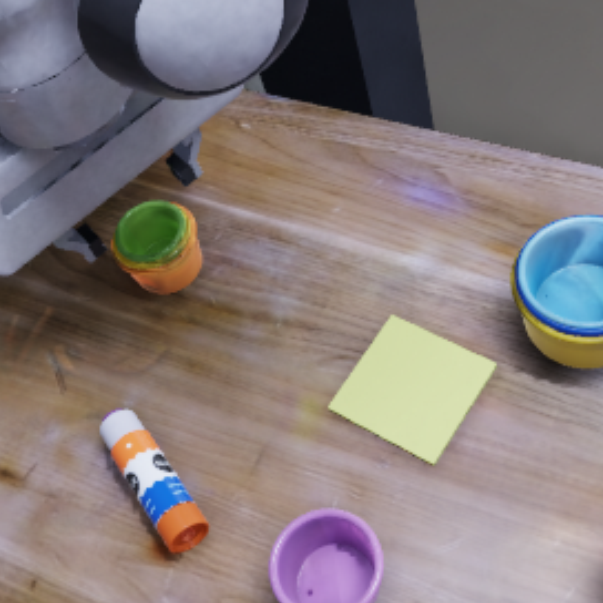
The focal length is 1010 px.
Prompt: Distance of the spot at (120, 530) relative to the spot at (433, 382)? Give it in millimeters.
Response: 214

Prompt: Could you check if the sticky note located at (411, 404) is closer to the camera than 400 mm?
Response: no

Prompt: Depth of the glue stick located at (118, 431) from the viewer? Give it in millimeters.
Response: 629

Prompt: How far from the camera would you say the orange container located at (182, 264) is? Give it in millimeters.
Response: 686

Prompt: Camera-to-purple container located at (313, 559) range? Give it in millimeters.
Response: 582

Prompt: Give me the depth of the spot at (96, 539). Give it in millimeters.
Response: 622

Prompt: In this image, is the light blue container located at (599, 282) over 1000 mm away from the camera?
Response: no

